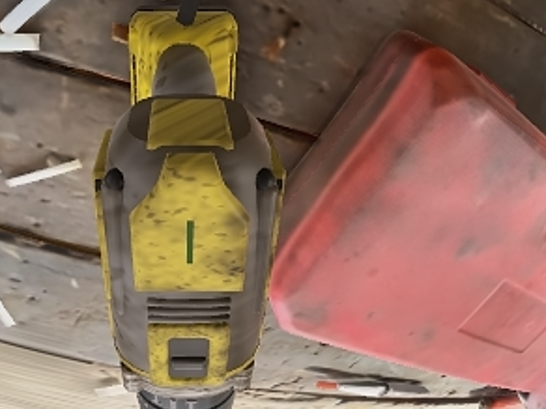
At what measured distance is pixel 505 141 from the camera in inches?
11.57

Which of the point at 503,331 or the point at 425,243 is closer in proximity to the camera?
the point at 425,243

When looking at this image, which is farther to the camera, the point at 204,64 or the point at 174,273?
the point at 204,64

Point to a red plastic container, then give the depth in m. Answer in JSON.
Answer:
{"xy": [429, 178], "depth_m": 0.299}

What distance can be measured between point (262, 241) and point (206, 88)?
0.11 meters

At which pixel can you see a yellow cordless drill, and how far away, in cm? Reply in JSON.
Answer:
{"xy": [191, 146], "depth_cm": 11.5}

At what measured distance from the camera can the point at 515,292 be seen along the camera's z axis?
38.7cm

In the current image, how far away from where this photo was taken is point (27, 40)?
283mm

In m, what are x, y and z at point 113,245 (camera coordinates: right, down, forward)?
(-0.043, 0.012, 0.124)

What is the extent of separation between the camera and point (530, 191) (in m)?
0.32

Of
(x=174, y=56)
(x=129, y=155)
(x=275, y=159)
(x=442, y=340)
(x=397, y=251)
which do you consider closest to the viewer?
(x=129, y=155)

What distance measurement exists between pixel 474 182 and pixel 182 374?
23.7 cm

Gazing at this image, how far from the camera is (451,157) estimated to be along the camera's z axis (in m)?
0.29

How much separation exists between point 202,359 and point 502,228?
0.28 meters

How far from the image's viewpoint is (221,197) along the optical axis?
4.52 inches

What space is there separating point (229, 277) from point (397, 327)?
0.938ft

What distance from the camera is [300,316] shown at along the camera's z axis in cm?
35.0

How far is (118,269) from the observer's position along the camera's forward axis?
129 mm

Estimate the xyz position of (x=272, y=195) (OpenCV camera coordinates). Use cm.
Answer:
(0.0, -0.2, 12.4)
